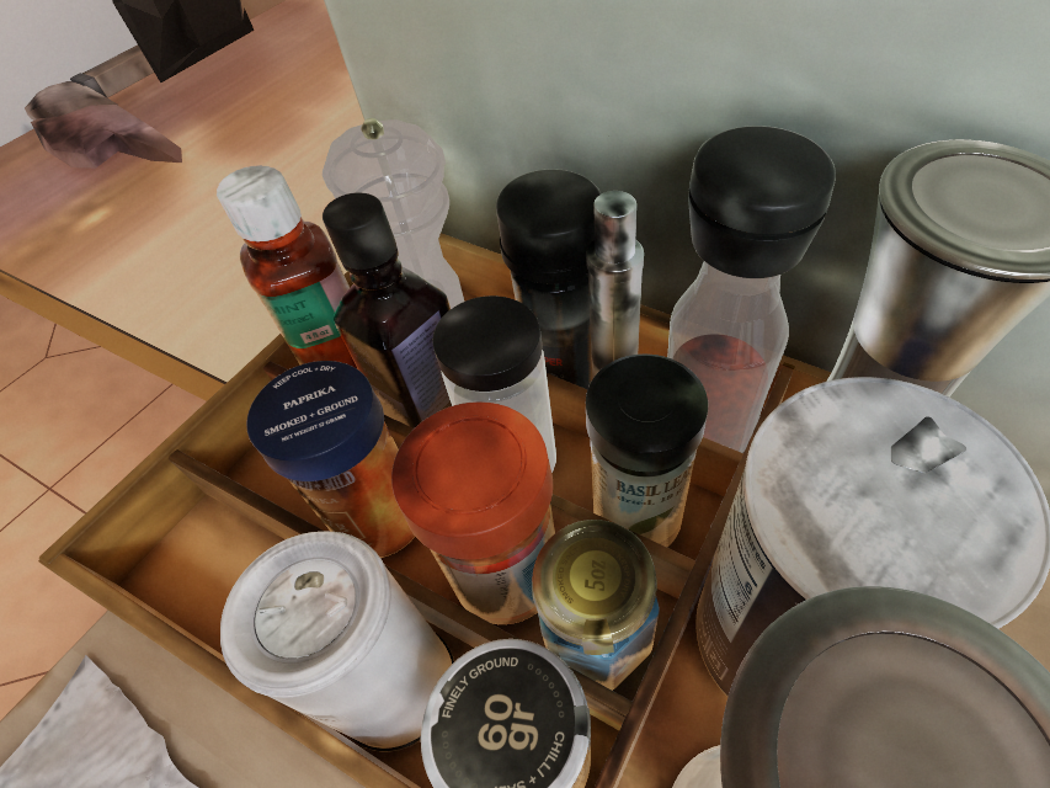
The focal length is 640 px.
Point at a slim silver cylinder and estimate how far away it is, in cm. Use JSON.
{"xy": [618, 250], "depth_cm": 25.9}
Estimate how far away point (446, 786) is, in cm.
19.4
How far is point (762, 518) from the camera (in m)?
0.183
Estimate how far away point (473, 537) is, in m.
0.214
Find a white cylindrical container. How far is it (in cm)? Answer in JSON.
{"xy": [282, 632], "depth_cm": 19.5}
